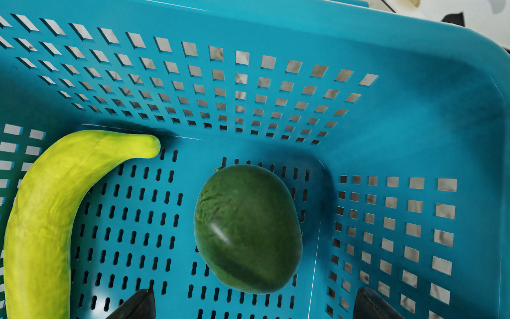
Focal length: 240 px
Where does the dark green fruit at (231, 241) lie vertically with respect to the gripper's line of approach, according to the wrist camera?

Up 0.2 inches.

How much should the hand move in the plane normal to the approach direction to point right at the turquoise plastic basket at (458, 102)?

Right 3.1 inches, up 2.8 inches.

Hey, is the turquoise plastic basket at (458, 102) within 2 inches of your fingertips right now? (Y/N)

N.

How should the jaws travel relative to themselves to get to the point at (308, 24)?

Right 0.7 inches, up 3.8 inches, forward 0.9 inches.

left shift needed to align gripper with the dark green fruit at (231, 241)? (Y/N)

Y.

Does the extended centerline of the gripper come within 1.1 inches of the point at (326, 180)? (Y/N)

N.

